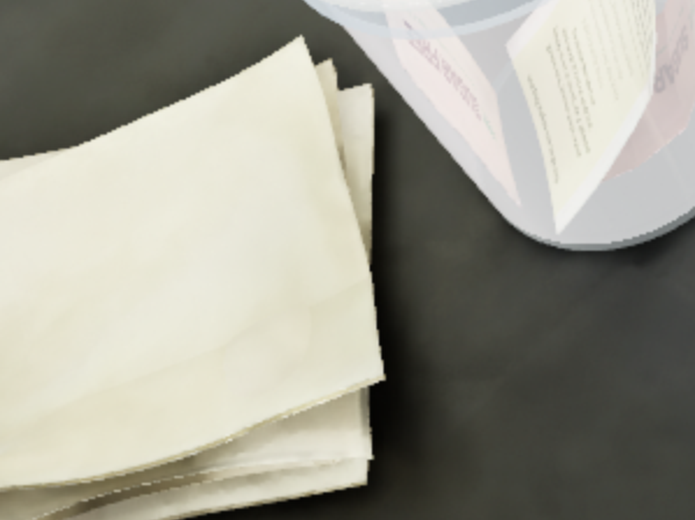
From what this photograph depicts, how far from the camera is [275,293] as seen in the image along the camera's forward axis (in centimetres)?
91.2

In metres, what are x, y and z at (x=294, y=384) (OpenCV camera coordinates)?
(-0.012, 0.027, 0.885)

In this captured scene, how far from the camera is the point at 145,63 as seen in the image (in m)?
0.97

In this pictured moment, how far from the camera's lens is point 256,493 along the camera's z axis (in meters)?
0.89

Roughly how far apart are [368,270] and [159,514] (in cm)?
7.1

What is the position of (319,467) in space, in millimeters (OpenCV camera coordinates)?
(-6, 45, 885)

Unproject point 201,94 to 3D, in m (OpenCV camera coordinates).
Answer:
(-0.034, -0.039, 0.949)

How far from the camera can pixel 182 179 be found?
0.94 metres

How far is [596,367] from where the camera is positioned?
0.88 m

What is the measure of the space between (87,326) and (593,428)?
0.418 ft

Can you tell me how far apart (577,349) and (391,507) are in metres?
0.05

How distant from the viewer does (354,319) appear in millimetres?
893

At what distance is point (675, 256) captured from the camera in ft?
2.90

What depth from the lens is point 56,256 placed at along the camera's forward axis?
0.94m

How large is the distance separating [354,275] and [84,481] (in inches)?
3.00

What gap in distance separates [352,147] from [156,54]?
6.8 cm

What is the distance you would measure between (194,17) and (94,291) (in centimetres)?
8.1

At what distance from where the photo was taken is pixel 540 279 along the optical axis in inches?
35.24
